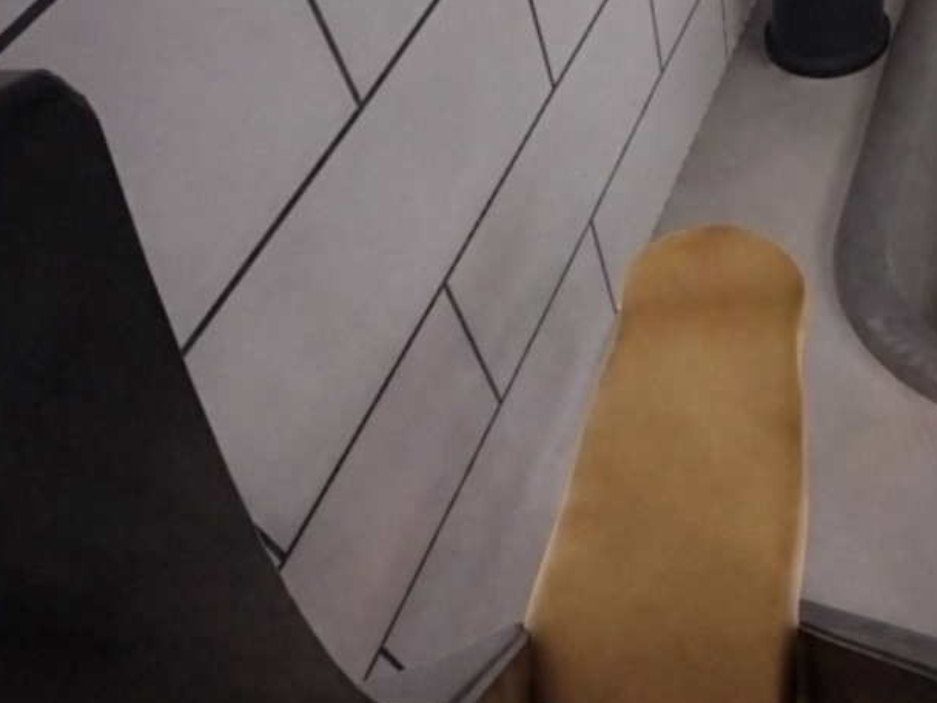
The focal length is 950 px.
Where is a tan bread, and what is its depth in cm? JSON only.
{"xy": [641, 629], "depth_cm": 11.2}
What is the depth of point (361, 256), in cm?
13.3
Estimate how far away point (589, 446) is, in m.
0.129
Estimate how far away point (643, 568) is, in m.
0.117
